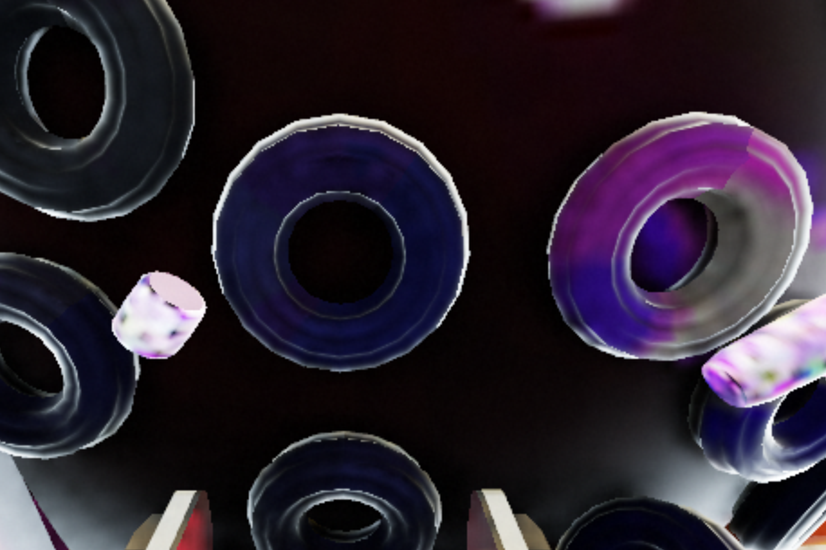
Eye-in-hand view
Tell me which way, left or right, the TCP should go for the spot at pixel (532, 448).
right
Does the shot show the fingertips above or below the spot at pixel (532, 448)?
below
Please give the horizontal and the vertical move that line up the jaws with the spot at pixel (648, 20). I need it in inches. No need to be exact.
2 right, then 5 up
